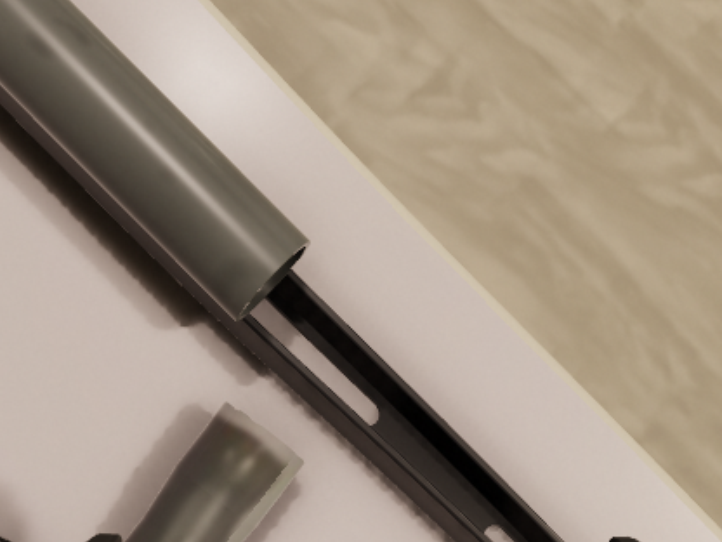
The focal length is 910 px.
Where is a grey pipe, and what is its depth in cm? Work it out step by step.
Pixel: (231, 259)
Endpoints: (51, 135), (128, 58)
Size in pixels = √((128 − 51)² + (135 − 58)²) = 109 px
Real size ≈ 2.6 cm
Depth = focal length × real size / size in pixels = 910 × 2.6 / 109 = 21.7 cm
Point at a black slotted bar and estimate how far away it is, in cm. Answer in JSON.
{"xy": [481, 497], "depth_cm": 24.2}
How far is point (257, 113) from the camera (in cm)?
25.2
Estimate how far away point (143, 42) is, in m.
0.250
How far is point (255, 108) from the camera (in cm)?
25.2
